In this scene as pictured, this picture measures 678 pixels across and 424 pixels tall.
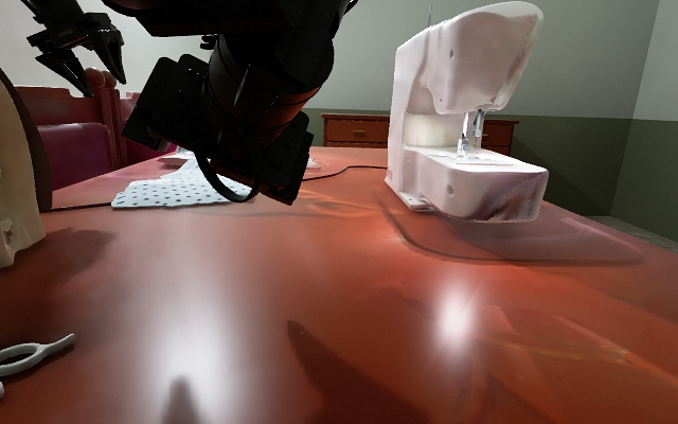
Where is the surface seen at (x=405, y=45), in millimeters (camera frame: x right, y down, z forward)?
(121, -304, 708)

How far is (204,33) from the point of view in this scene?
0.579 ft

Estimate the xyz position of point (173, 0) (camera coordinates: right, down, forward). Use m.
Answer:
(-0.065, -0.083, 0.153)

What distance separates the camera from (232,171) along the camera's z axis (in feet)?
0.919

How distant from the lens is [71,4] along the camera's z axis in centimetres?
56.3

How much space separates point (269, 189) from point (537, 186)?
14.13 inches

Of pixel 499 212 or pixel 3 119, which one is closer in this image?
pixel 3 119

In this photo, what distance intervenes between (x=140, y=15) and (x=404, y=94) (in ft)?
1.932

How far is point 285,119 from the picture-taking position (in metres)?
0.221

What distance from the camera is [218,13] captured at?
0.169 metres

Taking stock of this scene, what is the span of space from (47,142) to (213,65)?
2.305 ft

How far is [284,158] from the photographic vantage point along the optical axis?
29.4cm

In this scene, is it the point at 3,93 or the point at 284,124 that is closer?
the point at 284,124

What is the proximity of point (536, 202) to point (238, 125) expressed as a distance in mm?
422

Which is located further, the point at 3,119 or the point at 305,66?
the point at 3,119

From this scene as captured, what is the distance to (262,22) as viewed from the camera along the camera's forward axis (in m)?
0.160

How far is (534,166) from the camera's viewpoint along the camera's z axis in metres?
0.523
